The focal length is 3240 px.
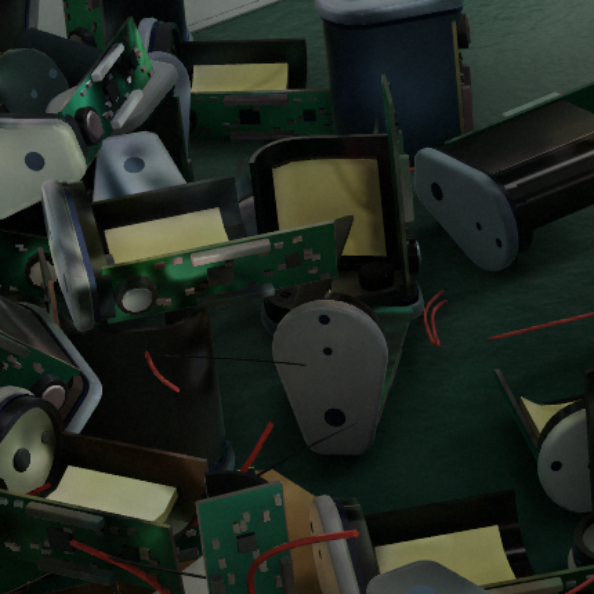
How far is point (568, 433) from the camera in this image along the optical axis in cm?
63.7

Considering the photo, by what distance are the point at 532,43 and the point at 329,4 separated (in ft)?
0.275

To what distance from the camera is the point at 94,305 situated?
0.644 metres

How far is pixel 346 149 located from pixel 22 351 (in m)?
0.125

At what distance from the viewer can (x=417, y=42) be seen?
0.770 metres

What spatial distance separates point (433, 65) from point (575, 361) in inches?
4.20

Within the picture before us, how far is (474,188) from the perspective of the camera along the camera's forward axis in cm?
72.4

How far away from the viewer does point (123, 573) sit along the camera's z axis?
570 millimetres

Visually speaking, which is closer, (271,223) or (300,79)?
(271,223)

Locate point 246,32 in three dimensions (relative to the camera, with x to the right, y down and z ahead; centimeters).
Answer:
(-1.3, -7.0, 85.5)

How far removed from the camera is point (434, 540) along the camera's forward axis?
2.053 ft

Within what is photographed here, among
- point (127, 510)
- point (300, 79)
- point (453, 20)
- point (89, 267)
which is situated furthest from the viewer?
point (300, 79)

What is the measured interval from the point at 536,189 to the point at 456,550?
12.5 centimetres

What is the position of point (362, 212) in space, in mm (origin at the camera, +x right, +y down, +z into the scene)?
(15, -19, 717)

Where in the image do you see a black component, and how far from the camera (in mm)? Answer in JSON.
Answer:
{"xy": [471, 199], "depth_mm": 726}

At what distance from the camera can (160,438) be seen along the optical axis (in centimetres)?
65.8

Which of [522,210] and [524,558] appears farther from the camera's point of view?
[522,210]

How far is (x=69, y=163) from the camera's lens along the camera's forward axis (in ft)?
2.213
